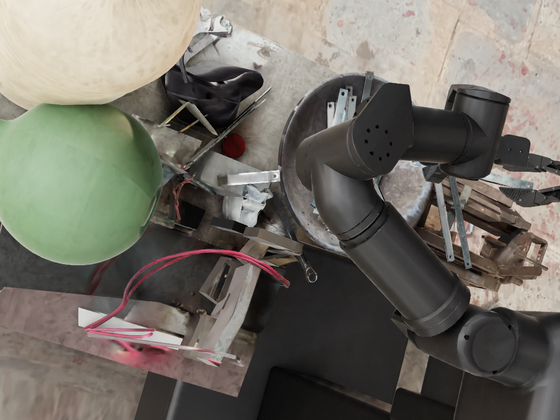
Input: How far off is the silver metal strip at (466, 255) from whoever took this picture? In metres, please.
Output: 1.70
Input: how far the green sphere at (60, 177) from the surface at (92, 279)
In metres, please.
Output: 0.31
Input: Which of the red cable at (93, 330) and the surface at (378, 371) is at the greater distance from the camera?
Output: surface at (378, 371)
Input: From where the camera sits, does the surface at (436, 35) lie nearer than the green sphere at (60, 177)? (yes/no)
Output: No.
Input: distance from camera to the surface at (453, 310)? In metres, please.
Output: 1.04
